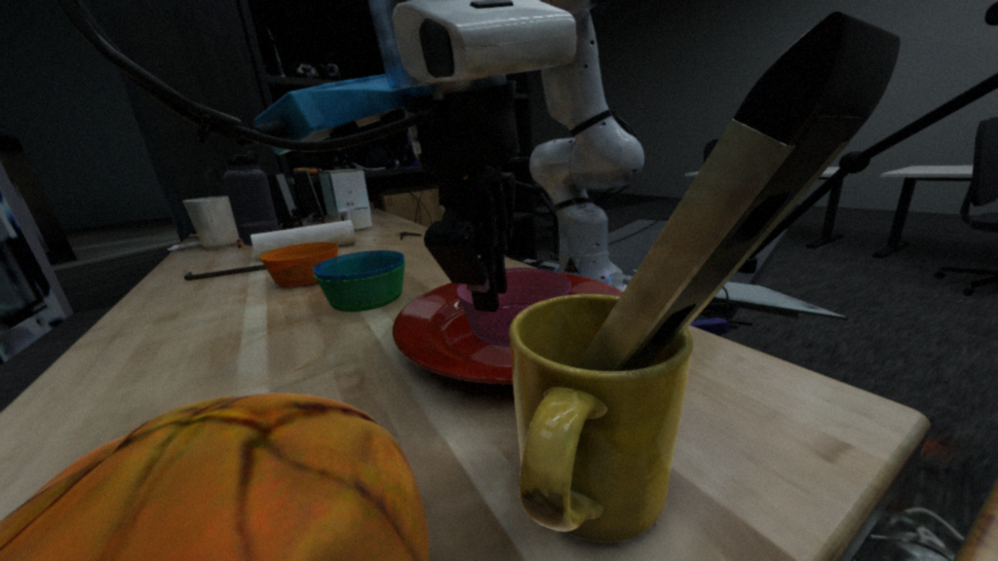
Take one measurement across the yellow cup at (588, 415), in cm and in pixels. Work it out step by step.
Actual span ≈ 7.6 cm
Edge pixels: (514, 403), (678, 431)
Span in the image = √((678 − 514)² + (431 − 403)²) = 166 px
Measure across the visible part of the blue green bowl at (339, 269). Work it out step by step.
Actual span ≈ 12.1 cm
Edge pixels: (313, 273), (404, 258)
Span in the image = √((404 − 313)² + (273 − 258)²) = 92 px
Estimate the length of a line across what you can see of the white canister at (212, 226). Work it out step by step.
Actual span ≈ 12.1 cm
Edge pixels: (205, 197), (218, 247)
Span in the image = √((218 − 205)² + (247 − 197)²) = 52 px
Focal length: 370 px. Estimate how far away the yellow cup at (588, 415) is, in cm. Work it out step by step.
Distance = focal length × actual span / span in the image = 370 × 7.6 / 166 = 16.9 cm
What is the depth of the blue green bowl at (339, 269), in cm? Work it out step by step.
Distance = focal length × actual span / span in the image = 370 × 12.1 / 92 = 48.7 cm
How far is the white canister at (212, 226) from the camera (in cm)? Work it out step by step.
Distance = focal length × actual span / span in the image = 370 × 12.1 / 52 = 86.1 cm
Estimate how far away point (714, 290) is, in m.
0.148
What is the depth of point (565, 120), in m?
0.711
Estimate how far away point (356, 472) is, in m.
0.115
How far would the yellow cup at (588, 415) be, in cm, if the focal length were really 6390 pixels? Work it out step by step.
Distance = focal length × actual span / span in the image = 6390 × 7.6 / 166 = 292.6 cm
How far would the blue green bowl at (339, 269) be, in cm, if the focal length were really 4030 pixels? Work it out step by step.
Distance = focal length × actual span / span in the image = 4030 × 12.1 / 92 = 530.0 cm
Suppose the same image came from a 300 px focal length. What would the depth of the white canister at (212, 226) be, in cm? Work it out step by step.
Distance = focal length × actual span / span in the image = 300 × 12.1 / 52 = 69.8 cm
